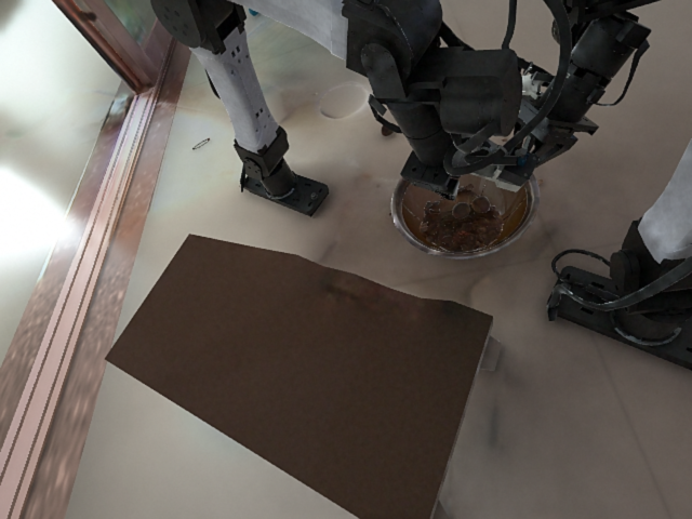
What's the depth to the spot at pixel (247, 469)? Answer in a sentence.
The camera depth at the spot at pixel (247, 469) is 53.5cm.

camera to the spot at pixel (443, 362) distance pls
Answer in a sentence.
The depth of the spot at pixel (443, 362) is 34.6cm.

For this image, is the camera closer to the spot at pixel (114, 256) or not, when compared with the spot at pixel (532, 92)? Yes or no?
no

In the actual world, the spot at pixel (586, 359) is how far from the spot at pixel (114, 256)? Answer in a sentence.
A straight line from the spot at pixel (586, 359) to the spot at pixel (114, 256) would be 91.8cm long.

